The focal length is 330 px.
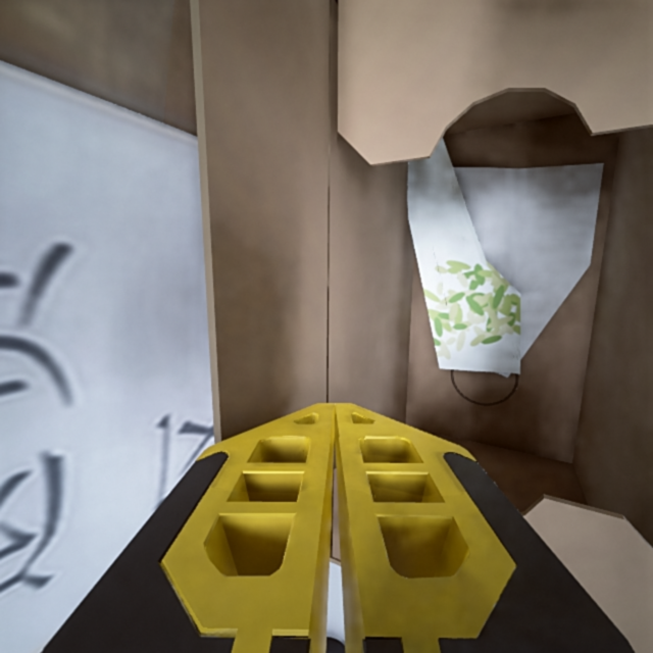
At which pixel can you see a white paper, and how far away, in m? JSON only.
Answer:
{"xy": [530, 243], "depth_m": 0.200}

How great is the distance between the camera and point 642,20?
76mm

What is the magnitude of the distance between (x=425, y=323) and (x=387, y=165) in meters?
0.114

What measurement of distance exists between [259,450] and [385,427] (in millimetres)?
28

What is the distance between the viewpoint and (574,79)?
8.3 cm

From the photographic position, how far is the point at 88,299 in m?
0.110

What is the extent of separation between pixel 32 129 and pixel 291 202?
0.227 ft

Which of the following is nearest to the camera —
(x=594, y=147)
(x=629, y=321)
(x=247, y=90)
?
(x=247, y=90)

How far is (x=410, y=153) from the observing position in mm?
104

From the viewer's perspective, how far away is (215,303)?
0.238 ft

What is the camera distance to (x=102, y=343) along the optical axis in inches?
4.68

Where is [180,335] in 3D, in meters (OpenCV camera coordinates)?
(-0.065, 0.004, 0.147)

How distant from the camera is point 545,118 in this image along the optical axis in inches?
7.48

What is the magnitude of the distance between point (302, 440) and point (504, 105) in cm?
20.2

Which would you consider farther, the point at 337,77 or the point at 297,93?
the point at 337,77

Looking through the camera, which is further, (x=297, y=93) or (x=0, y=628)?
(x=0, y=628)

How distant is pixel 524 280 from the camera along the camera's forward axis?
0.204 metres

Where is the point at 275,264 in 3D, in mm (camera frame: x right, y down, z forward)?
(-14, -17, 91)
